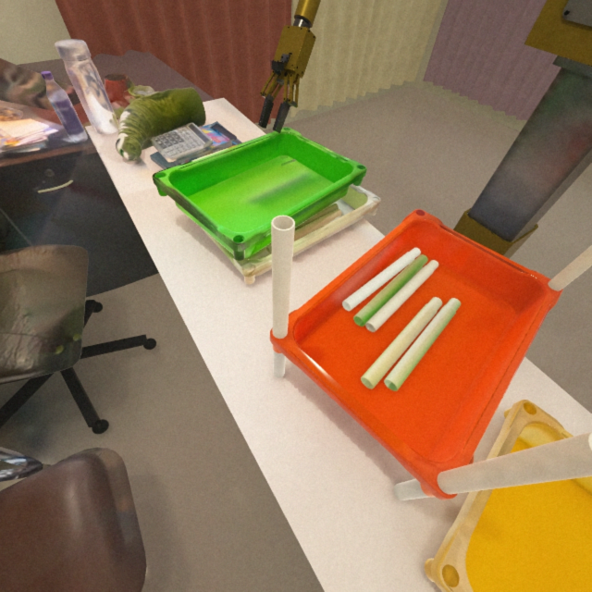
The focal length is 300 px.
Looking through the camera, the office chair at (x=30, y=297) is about 0.892 metres away.
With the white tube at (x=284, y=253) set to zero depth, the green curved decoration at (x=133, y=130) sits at 0.649 metres.
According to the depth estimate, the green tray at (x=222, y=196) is 0.774 metres from the camera.
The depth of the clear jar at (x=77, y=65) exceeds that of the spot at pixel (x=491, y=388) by 0.473 metres.
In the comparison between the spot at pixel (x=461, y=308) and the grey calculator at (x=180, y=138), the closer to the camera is the spot at pixel (x=461, y=308).
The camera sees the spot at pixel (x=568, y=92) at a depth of 0.593 metres.
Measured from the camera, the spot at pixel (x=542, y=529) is 0.446 metres away.
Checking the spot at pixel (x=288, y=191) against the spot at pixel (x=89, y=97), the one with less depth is the spot at pixel (x=288, y=191).
